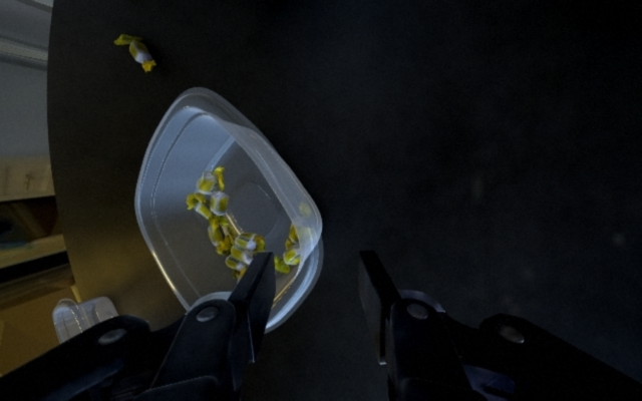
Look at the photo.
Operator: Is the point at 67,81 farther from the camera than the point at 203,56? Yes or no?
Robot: Yes.
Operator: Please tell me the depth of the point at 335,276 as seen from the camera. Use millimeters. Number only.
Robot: 189
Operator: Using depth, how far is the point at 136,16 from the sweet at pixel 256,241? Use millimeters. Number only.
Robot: 282
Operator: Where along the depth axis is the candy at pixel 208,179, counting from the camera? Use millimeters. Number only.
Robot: 217
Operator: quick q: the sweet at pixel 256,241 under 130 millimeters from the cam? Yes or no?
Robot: No.
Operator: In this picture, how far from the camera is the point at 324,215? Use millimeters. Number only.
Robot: 183
